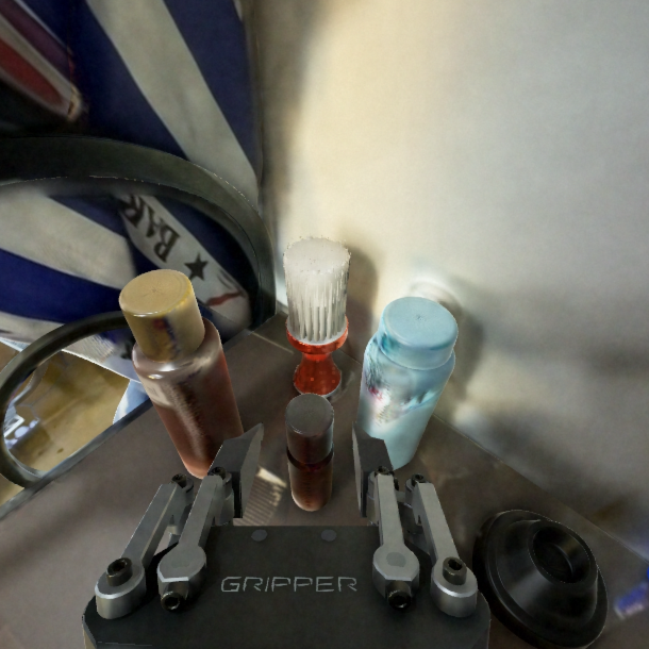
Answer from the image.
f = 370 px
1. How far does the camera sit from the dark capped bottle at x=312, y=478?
Around 244 mm
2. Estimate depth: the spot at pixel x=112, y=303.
Around 299 mm
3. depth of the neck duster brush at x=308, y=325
Around 286 mm
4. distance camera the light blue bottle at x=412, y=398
Around 228 mm
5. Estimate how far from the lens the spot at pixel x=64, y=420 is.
Around 1266 mm
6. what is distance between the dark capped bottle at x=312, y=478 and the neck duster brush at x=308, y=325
Around 110 mm
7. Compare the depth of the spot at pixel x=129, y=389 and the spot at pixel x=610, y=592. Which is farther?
The spot at pixel x=129, y=389
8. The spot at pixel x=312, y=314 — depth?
Around 278 mm
